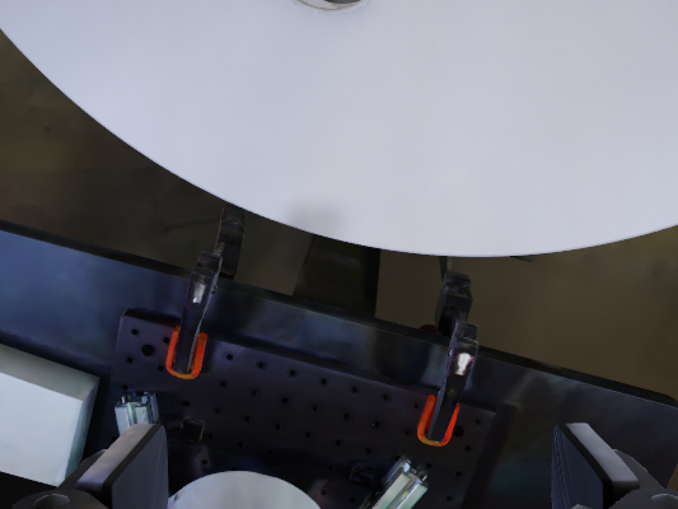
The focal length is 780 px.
What's the depth of point 50,201 in this frame? Answer: 143.6 centimetres
Guess how far point 496,317 is from the lens. Answer: 143.5 centimetres
I'd like the distance from the camera to point 527,71. Answer: 57.8 centimetres
How far does the camera sit from point 59,15? Answer: 59.3 centimetres
I want to know how far point 321,500 is from the camera. Answer: 65.8 centimetres
which is deeper point 659,363 or point 238,210 Answer: point 659,363
